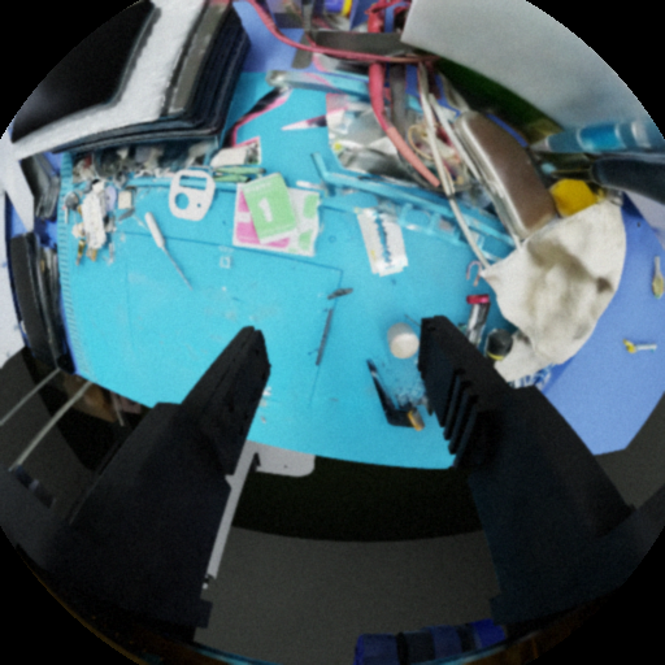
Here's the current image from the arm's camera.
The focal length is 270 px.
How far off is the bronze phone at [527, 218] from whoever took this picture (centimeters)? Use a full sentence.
Relative to the camera, the bronze phone at [527, 218] sits at a depth of 11.0 centimetres.

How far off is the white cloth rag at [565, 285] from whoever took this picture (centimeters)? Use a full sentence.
Relative to the camera, the white cloth rag at [565, 285] sits at a depth of 11.0 centimetres.

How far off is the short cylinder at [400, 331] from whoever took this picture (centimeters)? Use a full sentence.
Relative to the camera, the short cylinder at [400, 331] sits at a depth of 15.5 centimetres.

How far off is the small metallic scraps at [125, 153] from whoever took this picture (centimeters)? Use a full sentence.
Relative to the camera, the small metallic scraps at [125, 153] sits at a depth of 11.1 centimetres.

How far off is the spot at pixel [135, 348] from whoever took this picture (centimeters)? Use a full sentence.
Relative to the camera, the spot at pixel [135, 348] sits at a depth of 18.6 centimetres.

